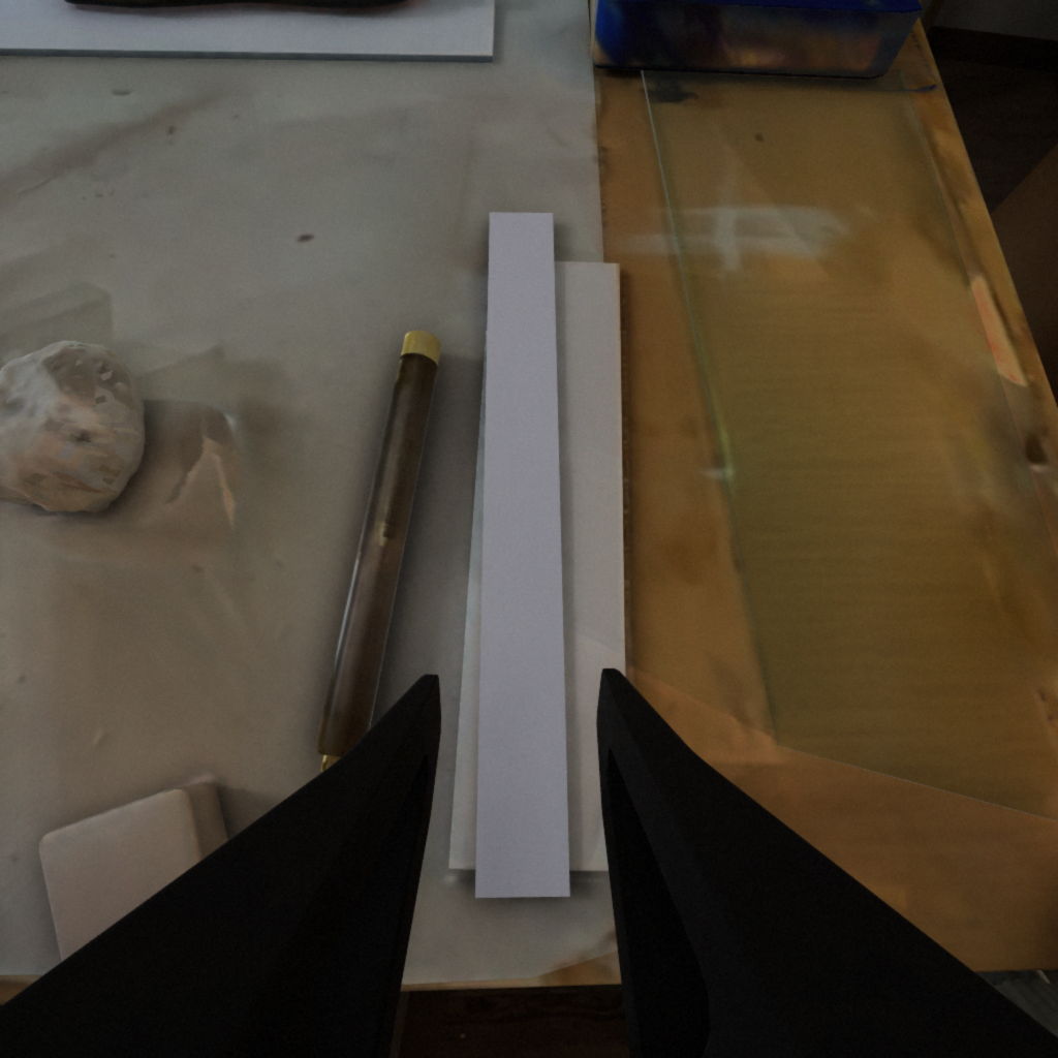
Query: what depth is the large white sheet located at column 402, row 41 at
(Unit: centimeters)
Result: Around 24.2 cm.
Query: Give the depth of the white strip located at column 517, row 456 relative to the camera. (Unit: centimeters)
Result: Around 18.0 cm.
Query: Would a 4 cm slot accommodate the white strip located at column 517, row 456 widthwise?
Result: Yes.
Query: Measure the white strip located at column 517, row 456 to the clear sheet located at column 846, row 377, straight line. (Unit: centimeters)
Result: Around 11.7 cm.
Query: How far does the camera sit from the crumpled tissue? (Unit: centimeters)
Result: Around 15.1 cm.
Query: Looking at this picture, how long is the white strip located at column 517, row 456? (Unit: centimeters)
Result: Around 21.9 cm.
